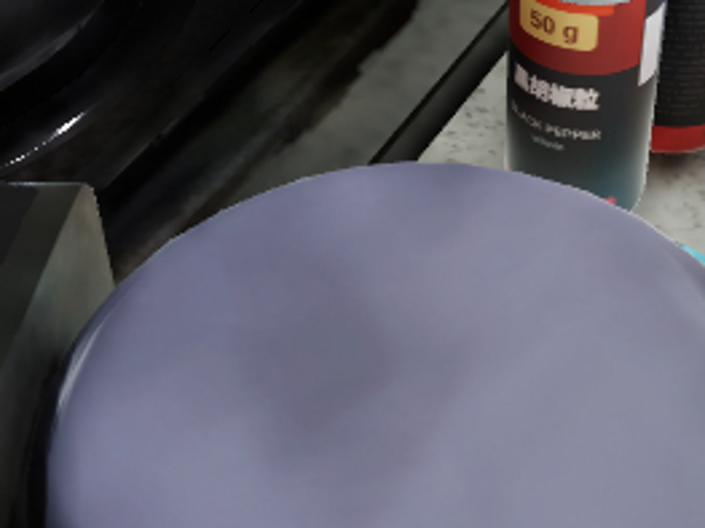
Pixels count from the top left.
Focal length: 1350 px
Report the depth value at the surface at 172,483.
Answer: From where the picture was taken, the surface at 172,483 is about 66 mm away.
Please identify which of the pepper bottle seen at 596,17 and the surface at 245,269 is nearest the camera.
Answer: Between the pepper bottle seen at 596,17 and the surface at 245,269, the one closer to the camera is the surface at 245,269.
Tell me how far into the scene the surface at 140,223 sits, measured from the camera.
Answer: The camera sees the surface at 140,223 at a depth of 324 mm.
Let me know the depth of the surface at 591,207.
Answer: The surface at 591,207 appears at a camera distance of 77 mm.
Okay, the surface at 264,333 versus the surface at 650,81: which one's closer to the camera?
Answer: Between the surface at 264,333 and the surface at 650,81, the one closer to the camera is the surface at 264,333.
